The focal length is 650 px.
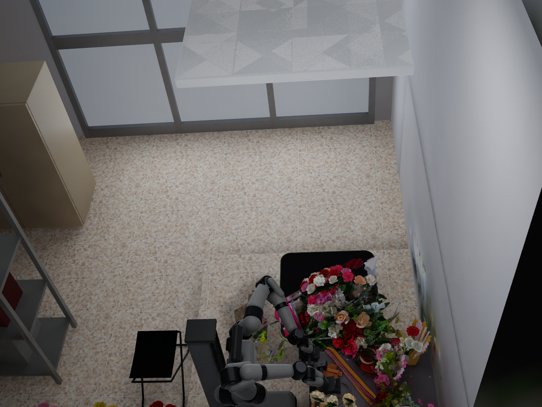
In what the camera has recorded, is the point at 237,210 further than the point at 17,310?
Yes

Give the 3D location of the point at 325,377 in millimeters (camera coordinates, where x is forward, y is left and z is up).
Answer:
(2728, -231, -732)

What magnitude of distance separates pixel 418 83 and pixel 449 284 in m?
1.270

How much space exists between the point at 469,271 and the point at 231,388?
1038 millimetres

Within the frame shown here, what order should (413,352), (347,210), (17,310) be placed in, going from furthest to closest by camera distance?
(347,210), (17,310), (413,352)

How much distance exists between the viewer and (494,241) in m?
2.120

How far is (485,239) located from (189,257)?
2.682 metres

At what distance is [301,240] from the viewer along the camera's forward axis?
4.582 meters

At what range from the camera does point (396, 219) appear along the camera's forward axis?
4.631 metres

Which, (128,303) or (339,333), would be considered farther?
(128,303)

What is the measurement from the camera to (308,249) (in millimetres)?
4523

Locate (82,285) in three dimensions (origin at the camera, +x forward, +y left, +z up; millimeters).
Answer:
(4497, 1306, -565)

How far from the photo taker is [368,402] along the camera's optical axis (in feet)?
10.547

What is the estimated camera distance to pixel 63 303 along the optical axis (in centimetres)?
406.6

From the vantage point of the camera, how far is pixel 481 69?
2.206 m

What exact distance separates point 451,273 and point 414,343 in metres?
0.462

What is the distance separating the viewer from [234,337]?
110.44 inches
